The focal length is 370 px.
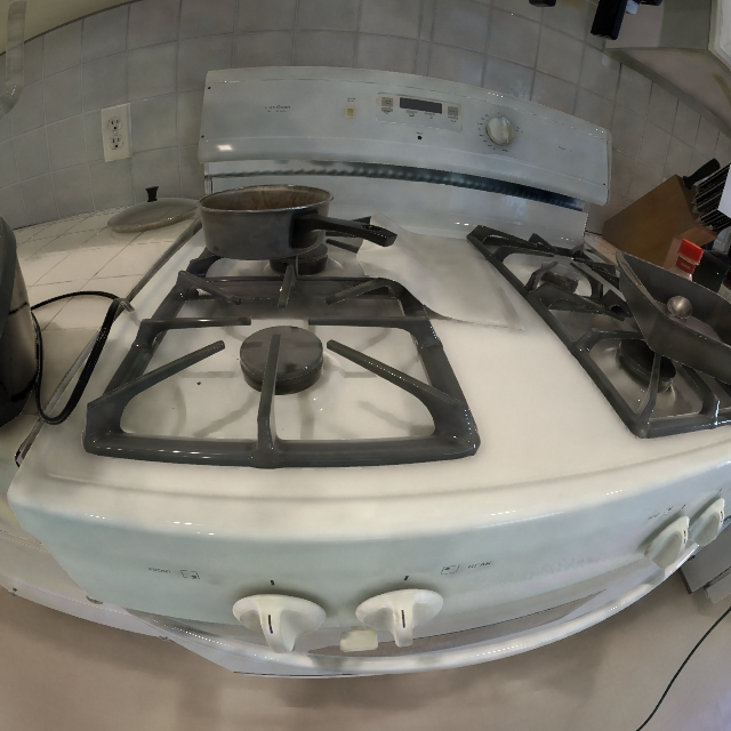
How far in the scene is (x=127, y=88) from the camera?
1.502ft

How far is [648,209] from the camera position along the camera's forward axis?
0.578 m

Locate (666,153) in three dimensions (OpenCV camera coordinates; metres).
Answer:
(0.772, -0.543, 0.607)

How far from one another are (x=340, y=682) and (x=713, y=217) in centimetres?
134.2

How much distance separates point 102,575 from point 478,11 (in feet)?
3.042

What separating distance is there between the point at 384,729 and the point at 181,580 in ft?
2.986

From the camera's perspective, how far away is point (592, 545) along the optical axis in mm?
209

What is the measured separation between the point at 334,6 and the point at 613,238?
0.774 metres

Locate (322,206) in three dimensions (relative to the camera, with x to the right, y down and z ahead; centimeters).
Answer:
(-4.6, -17.1, 36.9)

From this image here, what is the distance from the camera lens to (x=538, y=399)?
0.876 ft

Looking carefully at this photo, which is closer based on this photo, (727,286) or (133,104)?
(727,286)

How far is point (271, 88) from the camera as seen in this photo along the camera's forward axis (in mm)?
445

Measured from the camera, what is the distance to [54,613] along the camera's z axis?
25.68 inches

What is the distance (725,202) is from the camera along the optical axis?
0.355 meters

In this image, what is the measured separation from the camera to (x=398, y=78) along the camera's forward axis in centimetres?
46.0

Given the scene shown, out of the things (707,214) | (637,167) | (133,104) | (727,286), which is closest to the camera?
(727,286)

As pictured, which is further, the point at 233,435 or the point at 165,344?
the point at 165,344
